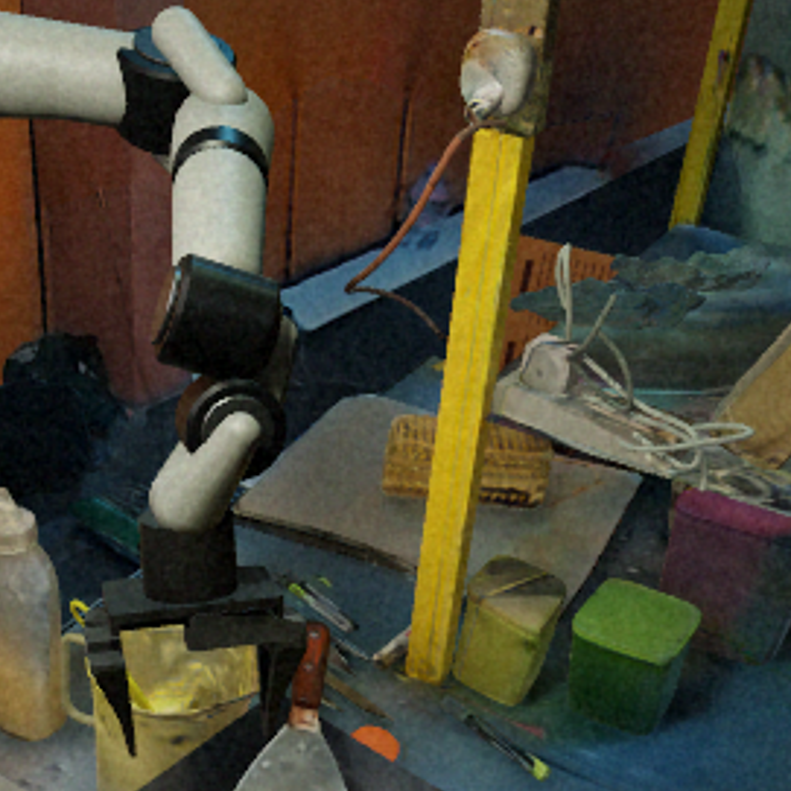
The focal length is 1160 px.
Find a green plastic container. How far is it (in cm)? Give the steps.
Location: (620, 678)
Edge pixels: (569, 680), (677, 688)
Apparent size = √((677 - 569)² + (688 - 680)²) = 108 px
True size ≈ 10.3 cm
Depth = focal length × true size / apparent size = 1160 × 10.3 / 108 = 110.6 cm
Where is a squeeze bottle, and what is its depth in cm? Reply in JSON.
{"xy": [24, 626], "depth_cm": 94.6}
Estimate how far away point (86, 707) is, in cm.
105.3
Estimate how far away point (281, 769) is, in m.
0.791
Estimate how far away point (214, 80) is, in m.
0.773
